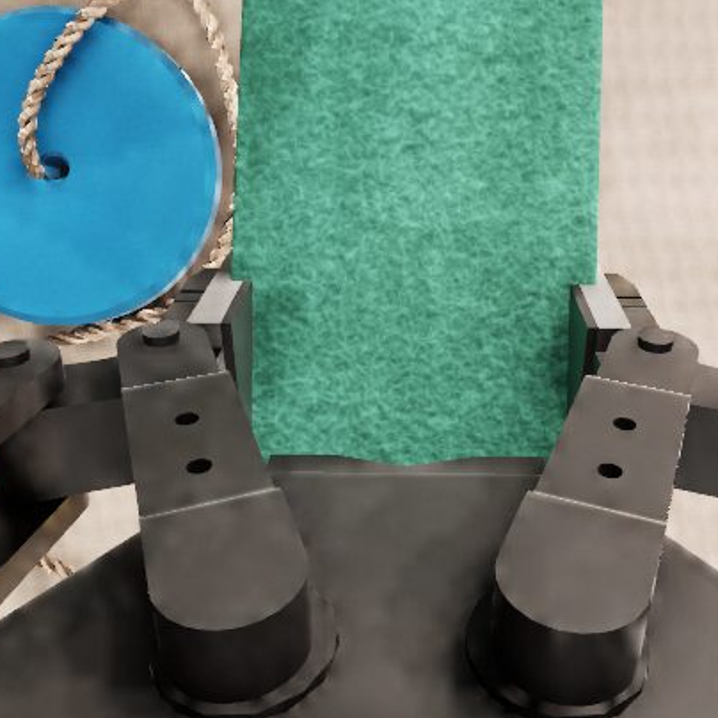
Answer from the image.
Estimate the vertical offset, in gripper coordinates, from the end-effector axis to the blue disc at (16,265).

down 39 millimeters

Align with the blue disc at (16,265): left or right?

left

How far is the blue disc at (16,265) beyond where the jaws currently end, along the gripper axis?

around 115 millimeters

